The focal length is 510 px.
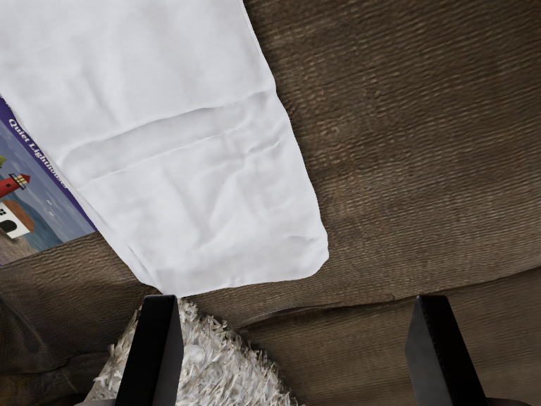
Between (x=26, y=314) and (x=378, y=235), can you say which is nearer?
(x=378, y=235)

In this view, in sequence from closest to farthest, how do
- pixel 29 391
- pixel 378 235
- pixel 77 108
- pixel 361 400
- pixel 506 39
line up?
pixel 506 39, pixel 77 108, pixel 378 235, pixel 361 400, pixel 29 391

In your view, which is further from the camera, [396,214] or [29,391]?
[29,391]

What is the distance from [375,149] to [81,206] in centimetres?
23.2

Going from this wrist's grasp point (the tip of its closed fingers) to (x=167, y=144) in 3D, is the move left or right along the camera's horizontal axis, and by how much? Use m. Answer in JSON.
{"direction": "left", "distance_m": 0.078}

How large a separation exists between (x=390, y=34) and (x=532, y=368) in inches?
14.99

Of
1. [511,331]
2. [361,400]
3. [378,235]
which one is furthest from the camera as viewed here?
[361,400]

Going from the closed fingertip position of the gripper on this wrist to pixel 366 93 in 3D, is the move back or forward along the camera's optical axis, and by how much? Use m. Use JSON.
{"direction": "forward", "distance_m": 0.210}

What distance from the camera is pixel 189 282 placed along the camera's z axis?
44.8 cm

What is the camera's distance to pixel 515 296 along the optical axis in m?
0.47

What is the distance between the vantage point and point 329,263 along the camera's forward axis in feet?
1.48

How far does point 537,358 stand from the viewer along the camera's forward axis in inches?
19.76

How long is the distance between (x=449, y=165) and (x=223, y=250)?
192 millimetres

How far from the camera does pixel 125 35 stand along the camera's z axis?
321 millimetres

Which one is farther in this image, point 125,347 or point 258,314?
point 258,314

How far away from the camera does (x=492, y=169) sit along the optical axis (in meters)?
0.37

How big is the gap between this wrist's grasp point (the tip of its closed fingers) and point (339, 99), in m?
0.24

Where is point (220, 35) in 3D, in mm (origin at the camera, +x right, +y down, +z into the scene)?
(-31, -105, 321)

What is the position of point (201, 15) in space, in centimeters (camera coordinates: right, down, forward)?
(-4.3, -11.5, 31.5)

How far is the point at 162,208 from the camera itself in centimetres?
39.5

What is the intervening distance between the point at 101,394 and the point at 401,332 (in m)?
0.28

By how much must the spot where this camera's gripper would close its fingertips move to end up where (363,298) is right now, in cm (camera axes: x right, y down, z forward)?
(8.4, 6.5, 36.5)

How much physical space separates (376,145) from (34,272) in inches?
13.09

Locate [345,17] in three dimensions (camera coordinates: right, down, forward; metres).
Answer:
(0.045, -0.112, 0.310)

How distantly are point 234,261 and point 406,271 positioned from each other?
0.16 meters

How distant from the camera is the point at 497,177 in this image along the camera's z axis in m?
0.38

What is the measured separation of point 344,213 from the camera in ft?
1.33
